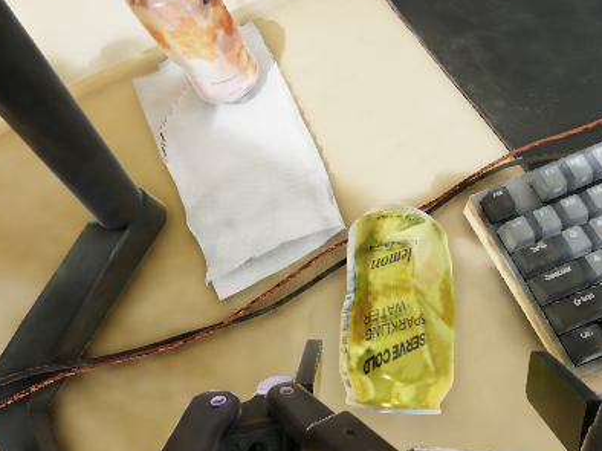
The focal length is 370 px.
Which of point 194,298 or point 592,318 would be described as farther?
point 194,298

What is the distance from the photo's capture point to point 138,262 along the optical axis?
1.080 ft

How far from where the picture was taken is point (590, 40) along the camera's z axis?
0.310 metres

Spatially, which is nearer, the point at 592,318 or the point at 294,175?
the point at 592,318

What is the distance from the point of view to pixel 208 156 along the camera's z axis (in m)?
0.358

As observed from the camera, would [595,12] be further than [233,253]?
Yes

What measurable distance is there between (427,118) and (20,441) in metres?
0.393

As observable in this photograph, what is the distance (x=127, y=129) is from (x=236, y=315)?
0.254 m

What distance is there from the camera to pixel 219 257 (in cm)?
30.2

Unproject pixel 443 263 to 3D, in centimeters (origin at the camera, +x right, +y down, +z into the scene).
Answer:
(9.1, 2.4, 21.7)

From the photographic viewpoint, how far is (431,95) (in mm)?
334

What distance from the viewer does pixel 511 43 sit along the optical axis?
33.2cm

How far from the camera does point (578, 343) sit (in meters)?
0.187

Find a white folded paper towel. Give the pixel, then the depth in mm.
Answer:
[277,184], 317 mm

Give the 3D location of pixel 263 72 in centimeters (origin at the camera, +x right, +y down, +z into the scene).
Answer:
(-3.3, -15.5, 39.1)

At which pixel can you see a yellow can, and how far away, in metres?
[413,337], 0.184 metres

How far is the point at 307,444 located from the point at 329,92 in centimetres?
33.9

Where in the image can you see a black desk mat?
(540, 72)

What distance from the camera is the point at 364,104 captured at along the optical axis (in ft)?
1.147

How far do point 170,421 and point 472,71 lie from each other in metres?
0.383
